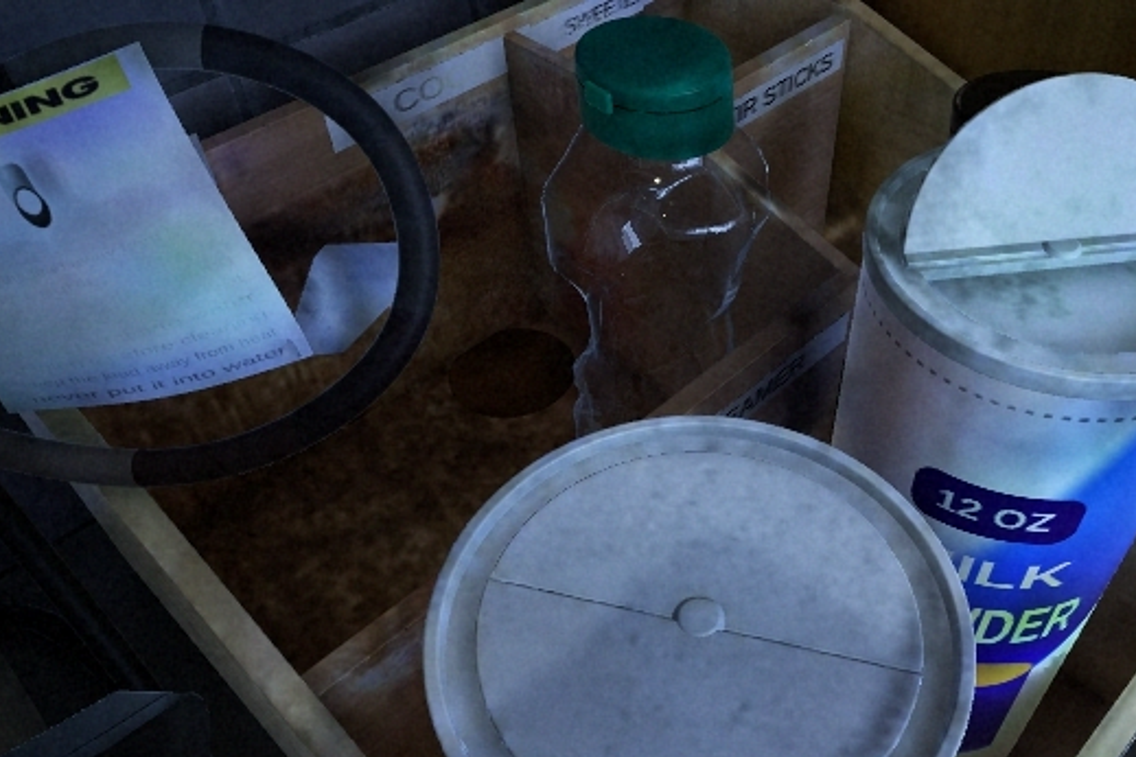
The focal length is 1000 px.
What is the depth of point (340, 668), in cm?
21.5
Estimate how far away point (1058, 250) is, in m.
0.196
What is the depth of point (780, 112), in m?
0.365
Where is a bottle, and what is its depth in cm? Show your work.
Position in the image: (670, 263)
Edge pixels: (547, 236), (768, 202)
Span in the image = √((768 - 547)² + (236 - 202)²) = 224 px
Actual span ≈ 6.0 cm
Depth = focal length · actual span / span in the image = 1000 · 6.0 / 224 = 26.8 cm
